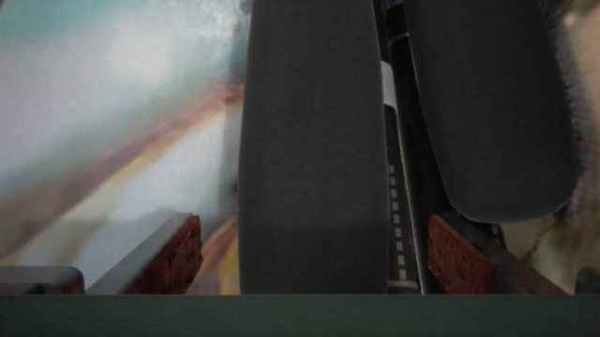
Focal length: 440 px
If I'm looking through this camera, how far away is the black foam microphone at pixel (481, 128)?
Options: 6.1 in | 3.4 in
6.1 in
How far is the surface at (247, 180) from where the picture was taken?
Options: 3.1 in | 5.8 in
5.8 in
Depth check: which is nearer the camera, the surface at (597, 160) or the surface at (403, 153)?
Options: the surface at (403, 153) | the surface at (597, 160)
the surface at (597, 160)
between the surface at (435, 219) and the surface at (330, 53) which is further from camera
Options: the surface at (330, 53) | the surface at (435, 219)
the surface at (330, 53)
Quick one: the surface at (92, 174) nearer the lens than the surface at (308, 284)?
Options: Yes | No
No
